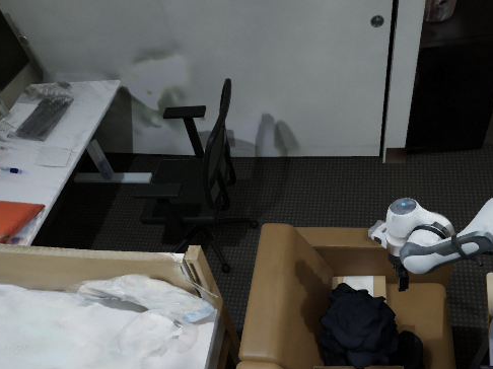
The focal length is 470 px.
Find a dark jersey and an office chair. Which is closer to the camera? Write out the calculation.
Dark jersey: at (351, 320), depth ≈ 164.4 cm
Office chair: at (199, 179), depth ≈ 269.3 cm
Compare the depths: 164.4 < 269.3
Answer: dark jersey
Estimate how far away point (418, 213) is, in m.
1.265
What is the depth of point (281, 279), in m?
1.746
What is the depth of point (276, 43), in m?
2.617
